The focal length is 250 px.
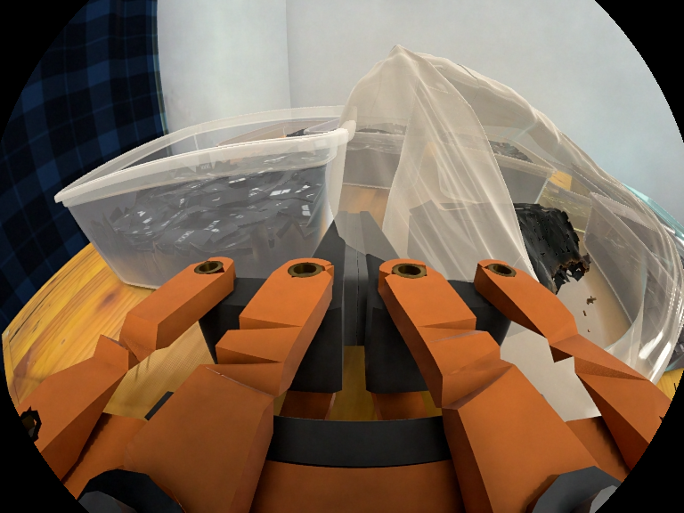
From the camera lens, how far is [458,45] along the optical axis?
1.065ft

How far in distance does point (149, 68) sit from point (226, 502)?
370 mm

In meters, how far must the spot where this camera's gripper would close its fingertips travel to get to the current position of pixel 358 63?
0.487

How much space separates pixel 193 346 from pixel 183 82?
1.140 ft

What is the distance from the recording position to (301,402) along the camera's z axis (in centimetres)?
4.5

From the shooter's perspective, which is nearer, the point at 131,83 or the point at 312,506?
the point at 312,506

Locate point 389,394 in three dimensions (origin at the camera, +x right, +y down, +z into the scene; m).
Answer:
(0.010, 0.029, 0.047)

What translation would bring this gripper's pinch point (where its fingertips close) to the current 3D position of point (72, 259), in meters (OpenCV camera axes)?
(-0.287, 0.013, 0.037)

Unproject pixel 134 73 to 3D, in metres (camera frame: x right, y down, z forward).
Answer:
(-0.241, -0.213, 0.158)

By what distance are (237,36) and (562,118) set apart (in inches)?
26.10

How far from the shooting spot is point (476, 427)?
0.047ft

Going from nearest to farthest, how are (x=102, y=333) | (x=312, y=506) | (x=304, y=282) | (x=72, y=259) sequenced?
1. (x=312, y=506)
2. (x=304, y=282)
3. (x=102, y=333)
4. (x=72, y=259)

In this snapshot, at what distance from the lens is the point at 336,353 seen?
0.043m

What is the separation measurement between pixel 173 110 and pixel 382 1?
17.46 inches

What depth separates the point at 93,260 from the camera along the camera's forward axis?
0.146 metres

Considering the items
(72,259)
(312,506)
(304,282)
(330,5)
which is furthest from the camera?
(330,5)

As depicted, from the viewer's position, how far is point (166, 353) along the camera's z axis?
88mm

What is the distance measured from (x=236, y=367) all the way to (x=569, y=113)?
26.24 inches

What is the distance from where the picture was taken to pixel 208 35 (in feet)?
0.748

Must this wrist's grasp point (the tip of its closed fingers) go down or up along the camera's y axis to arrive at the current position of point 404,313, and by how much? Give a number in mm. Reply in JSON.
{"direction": "down", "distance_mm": 17}

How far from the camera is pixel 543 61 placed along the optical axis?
0.892 ft

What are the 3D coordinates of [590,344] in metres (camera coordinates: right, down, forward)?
(0.035, 0.012, 0.021)

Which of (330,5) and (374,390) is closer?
(374,390)

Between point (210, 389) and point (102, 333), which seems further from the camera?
point (102, 333)

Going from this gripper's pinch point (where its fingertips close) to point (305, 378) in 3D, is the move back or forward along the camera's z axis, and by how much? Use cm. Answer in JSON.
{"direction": "back", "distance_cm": 6.6}

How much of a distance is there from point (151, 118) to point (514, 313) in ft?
1.190

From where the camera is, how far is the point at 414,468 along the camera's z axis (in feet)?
0.049
